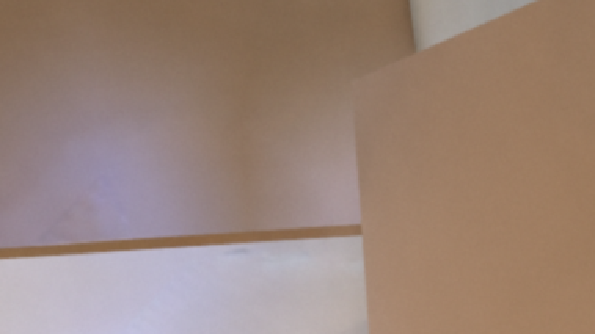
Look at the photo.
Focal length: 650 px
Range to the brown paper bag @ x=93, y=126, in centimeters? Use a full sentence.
In this image, the depth of the brown paper bag @ x=93, y=126 is roughly 46.3 centimetres.
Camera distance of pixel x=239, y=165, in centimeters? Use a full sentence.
Looking through the camera, pixel x=239, y=165 is about 46.2 centimetres away.
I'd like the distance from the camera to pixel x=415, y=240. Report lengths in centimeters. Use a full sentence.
The image puts pixel x=415, y=240 at a depth of 24.1 centimetres.
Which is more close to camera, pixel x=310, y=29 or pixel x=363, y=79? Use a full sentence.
In the comparison between pixel x=310, y=29 and pixel x=363, y=79, the closer to the camera is pixel x=363, y=79.
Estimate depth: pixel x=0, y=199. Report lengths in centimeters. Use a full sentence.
Pixel x=0, y=199 is at a depth of 45.0 centimetres.
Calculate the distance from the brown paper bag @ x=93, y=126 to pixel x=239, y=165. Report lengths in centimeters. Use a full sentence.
Measured point to point, the brown paper bag @ x=93, y=126 and pixel x=239, y=165 are 10.4 centimetres apart.
